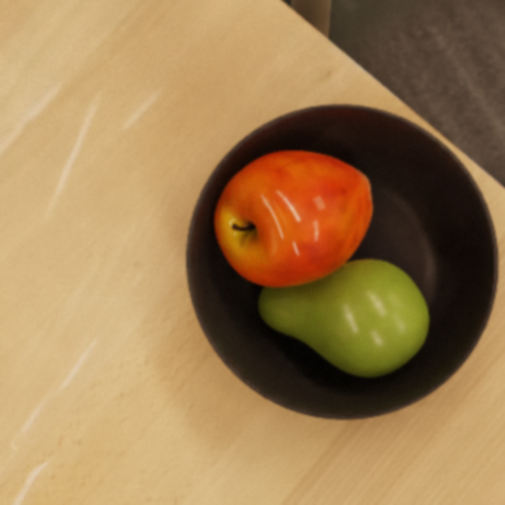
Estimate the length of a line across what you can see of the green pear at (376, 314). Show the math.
Real size ≈ 7.6 cm
Endpoints: (297, 338), (425, 301)
Apparent size = √((425 - 297)² + (338 - 301)²) = 133 px
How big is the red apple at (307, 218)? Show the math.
Real size ≈ 8.7 cm
Endpoints: (215, 218), (370, 218)
Apparent size = 370 - 215 = 155 px
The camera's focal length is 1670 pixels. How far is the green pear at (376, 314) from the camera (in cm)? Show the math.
Distance from the camera = focal length × real size / apparent size = 1670 × 7.6 / 133 = 95.4 cm
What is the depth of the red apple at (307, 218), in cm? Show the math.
Distance from the camera = focal length × real size / apparent size = 1670 × 8.7 / 155 = 93.7 cm
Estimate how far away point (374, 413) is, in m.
0.893
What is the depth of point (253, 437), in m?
0.956
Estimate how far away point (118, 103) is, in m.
0.980
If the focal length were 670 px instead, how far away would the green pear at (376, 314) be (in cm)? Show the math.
Distance from the camera = focal length × real size / apparent size = 670 × 7.6 / 133 = 38.3 cm
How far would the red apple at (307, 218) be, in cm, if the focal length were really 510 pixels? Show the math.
Distance from the camera = focal length × real size / apparent size = 510 × 8.7 / 155 = 28.6 cm
